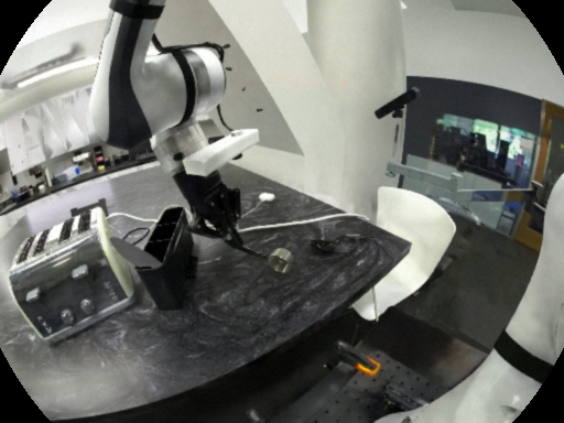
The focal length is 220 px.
**How far does the camera sit from the measuring scoop near (281, 259)? Reply in plain English.**
The depth is 40.4 centimetres.

**How far does the camera sit from the black utensil holder near (175, 238)? Reply in plain English.**
The depth is 41.7 centimetres.

**How far does the camera sit from point (165, 76)? Reply in plain English.**
The depth is 16.7 centimetres.

**How far does the camera sit from point (262, 356)? Reply in plain English.**
The depth is 28.8 centimetres.

